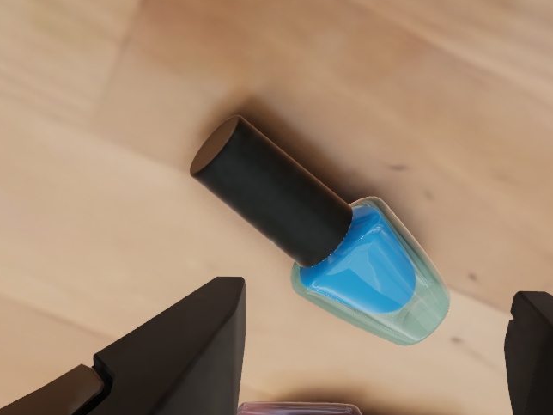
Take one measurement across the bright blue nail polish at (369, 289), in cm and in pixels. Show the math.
Physical size ≈ 2.3 cm
Edge pixels: (342, 319), (416, 241)
Size in pixels = √((416 - 342)² + (319 - 241)²) = 108 px
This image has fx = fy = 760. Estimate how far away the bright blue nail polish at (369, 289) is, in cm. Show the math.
Depth = focal length · physical size / size in pixels = 760 · 2.3 / 108 = 16.2 cm
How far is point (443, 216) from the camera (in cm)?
16.9
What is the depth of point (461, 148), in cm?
16.1
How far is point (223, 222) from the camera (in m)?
0.167
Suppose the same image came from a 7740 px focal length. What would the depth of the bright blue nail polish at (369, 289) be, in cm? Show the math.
Depth = focal length · physical size / size in pixels = 7740 · 2.3 / 108 = 164.8 cm
